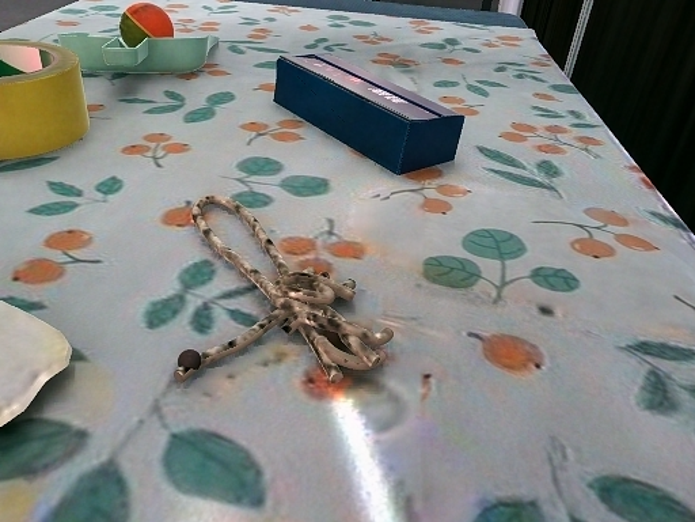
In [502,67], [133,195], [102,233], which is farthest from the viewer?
[502,67]

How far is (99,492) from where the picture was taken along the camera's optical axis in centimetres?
18.9

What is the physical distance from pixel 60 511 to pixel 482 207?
0.913 ft

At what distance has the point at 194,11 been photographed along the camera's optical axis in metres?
0.765

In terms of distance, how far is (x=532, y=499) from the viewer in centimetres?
19.9

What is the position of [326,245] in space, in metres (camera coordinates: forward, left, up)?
(0.321, 0.011, 0.008)

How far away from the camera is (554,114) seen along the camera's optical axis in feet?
1.738

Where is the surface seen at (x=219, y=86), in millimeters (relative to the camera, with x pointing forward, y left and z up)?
(527, 113, 154)

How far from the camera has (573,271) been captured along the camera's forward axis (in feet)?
1.043

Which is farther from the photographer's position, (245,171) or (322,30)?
(322,30)

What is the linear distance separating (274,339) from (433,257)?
0.106m

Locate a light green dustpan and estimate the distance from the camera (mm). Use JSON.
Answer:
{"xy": [194, 55], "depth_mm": 544}

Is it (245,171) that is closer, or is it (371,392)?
(371,392)

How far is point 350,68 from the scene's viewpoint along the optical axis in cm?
47.8

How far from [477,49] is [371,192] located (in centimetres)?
41.4

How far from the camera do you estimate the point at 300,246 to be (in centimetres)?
31.8

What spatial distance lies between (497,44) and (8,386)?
0.688 metres

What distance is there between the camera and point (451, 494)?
0.650ft
